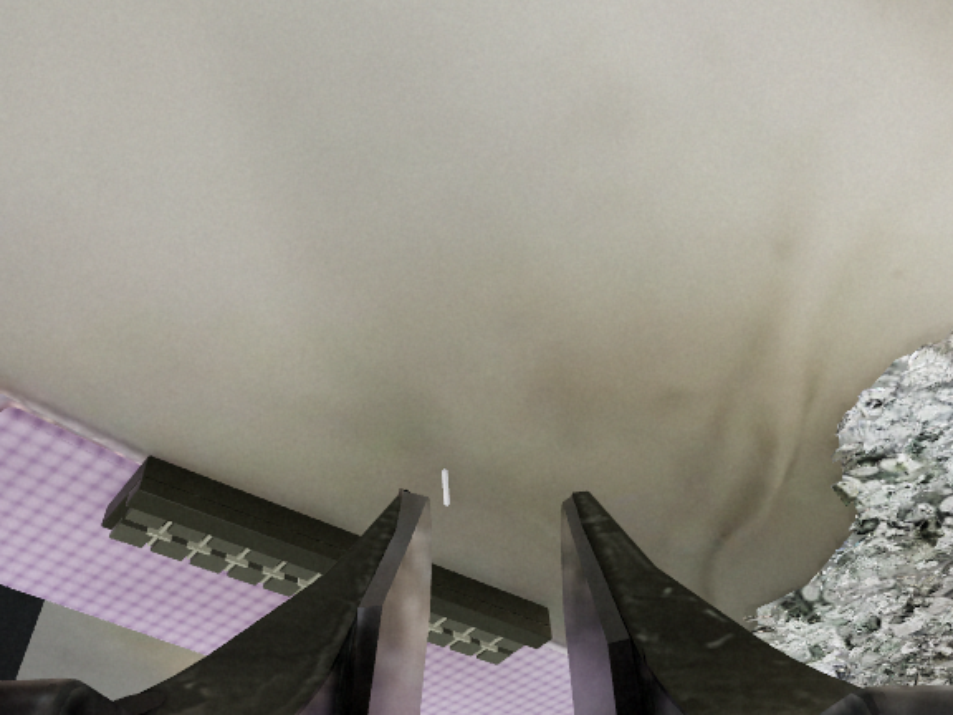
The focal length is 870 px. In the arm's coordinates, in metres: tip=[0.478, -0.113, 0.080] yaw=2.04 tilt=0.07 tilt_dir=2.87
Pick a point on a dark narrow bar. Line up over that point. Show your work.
Dark narrow bar: pixel (191, 507)
Where the gripper would land: (486, 410)
Offset right in the picture ≈ -0.052 m
Offset up in the picture ≈ -0.013 m
Picture right, in the arm's axes = (cos(yaw), sin(yaw)) = (cos(2.04), sin(2.04)) = (-0.452, 0.892)
Picture up, in the arm's axes = (-sin(yaw), cos(yaw)) = (-0.892, -0.452)
Move = offset right × picture right + offset up × picture up = -0.052 × (-0.452, 0.892) + (-0.013) × (-0.892, -0.452) = (0.035, -0.041) m
Target = tip + move = (0.478, -0.113) + (0.035, -0.041) = (0.513, -0.154) m
Distance to move = √(0.035² + (-0.041)²) = 0.054 m
Lined up before the move (within 0.02 m)? 0.054 ≥ 0.02, so no
